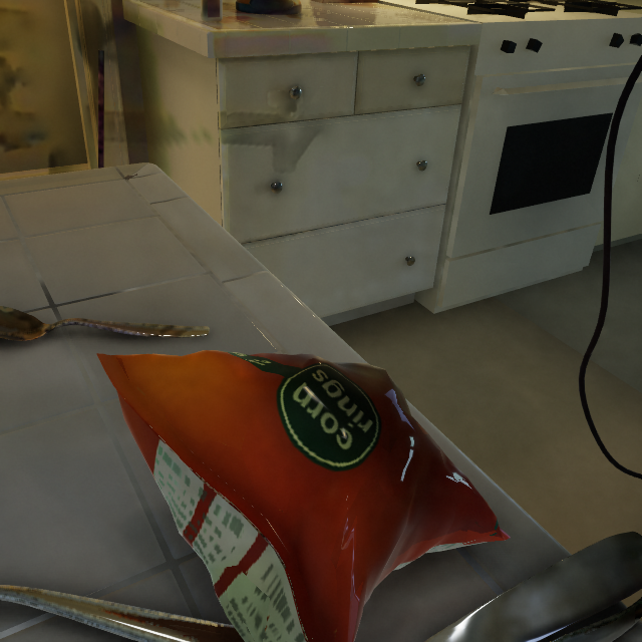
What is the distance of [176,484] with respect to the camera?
0.215 metres

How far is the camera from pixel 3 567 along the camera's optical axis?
9.81 inches

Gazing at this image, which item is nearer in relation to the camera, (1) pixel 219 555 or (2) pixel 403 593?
(1) pixel 219 555

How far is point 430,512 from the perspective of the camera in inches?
8.90

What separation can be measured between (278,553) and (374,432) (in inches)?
1.89

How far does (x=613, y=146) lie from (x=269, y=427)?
270 millimetres

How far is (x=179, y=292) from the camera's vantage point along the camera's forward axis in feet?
1.424

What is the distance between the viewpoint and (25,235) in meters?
0.497

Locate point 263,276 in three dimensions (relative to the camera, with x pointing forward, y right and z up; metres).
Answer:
(0.457, -0.041, 0.032)

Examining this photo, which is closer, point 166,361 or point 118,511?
point 166,361

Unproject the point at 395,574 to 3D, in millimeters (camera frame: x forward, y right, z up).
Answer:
(255, 30, -101)

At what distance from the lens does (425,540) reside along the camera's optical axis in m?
0.233

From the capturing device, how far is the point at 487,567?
0.260 meters

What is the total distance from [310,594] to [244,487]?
0.128ft

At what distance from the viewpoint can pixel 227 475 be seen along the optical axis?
20.9 cm

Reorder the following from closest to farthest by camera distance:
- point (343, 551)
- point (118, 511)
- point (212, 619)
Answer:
point (343, 551) < point (212, 619) < point (118, 511)

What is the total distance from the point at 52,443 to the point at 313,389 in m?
0.159

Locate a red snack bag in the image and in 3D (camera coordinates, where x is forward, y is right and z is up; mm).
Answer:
(317, 508), at (195, -1, -57)

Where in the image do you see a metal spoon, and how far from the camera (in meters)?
(18,323), 0.385 meters
